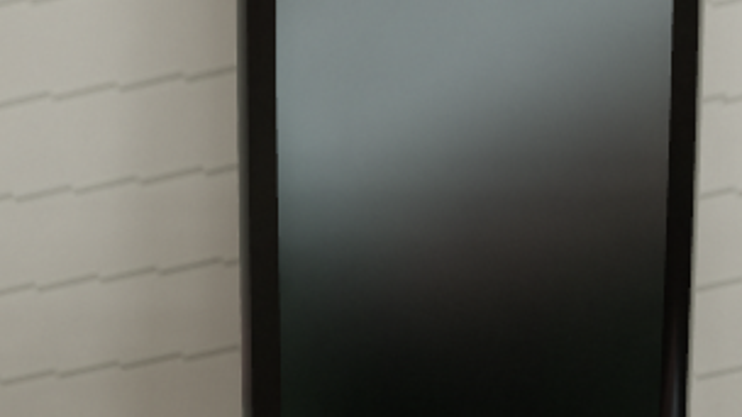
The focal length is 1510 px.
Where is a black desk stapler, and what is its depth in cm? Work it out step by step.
Pixel: (525, 25)
Edges: (239, 258), (697, 261)
Size in pixels = √((697 − 239)² + (261 − 258)²) = 458 px
Real size ≈ 2.5 cm
Distance from the camera = focal length × real size / size in pixels = 1510 × 2.5 / 458 = 8.2 cm
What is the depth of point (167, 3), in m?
0.121
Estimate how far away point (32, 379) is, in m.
0.130
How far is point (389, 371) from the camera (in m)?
0.083
